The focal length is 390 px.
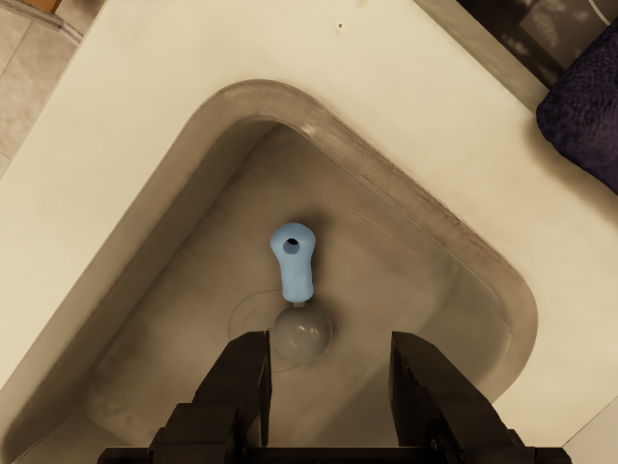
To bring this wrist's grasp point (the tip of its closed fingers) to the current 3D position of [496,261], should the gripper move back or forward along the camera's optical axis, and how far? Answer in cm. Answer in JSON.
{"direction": "forward", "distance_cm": 3.5}

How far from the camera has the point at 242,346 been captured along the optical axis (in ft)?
0.36

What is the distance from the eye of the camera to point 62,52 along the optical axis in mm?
779

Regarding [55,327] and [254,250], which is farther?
[254,250]

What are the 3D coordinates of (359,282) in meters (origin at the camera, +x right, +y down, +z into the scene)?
(0.031, 0.031, 0.232)

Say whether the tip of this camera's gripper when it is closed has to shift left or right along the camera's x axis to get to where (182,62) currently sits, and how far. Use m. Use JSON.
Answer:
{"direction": "left", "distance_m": 0.055}

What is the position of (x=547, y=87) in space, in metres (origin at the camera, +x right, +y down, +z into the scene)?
(0.089, -0.054, 0.142)

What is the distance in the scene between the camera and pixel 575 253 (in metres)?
0.16

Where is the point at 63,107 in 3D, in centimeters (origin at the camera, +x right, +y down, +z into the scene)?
(-9.4, -4.7, 15.0)

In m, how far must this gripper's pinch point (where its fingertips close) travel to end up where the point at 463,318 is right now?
0.11

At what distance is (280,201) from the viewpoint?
0.22 meters

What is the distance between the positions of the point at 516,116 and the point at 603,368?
12.4cm

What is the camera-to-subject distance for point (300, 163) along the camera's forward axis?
0.22m

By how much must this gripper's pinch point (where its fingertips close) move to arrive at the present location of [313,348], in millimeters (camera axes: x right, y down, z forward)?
(-5, 24, 98)

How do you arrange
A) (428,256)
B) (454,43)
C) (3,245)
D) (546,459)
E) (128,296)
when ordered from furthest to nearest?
(428,256) → (128,296) → (3,245) → (454,43) → (546,459)

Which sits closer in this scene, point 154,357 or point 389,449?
point 389,449

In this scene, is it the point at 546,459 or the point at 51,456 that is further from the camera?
the point at 51,456

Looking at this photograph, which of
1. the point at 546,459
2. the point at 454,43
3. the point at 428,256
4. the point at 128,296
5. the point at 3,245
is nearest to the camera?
the point at 546,459

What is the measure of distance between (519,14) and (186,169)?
13.4cm

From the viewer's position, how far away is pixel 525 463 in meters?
0.07

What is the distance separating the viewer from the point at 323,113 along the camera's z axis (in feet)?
0.47

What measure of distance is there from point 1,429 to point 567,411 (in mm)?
263

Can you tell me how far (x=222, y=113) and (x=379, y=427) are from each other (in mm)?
177

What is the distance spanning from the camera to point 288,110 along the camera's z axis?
0.473 feet

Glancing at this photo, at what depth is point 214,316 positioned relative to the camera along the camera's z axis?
0.783 feet

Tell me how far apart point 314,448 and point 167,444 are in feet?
0.10

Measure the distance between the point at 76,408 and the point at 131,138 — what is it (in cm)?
18.2
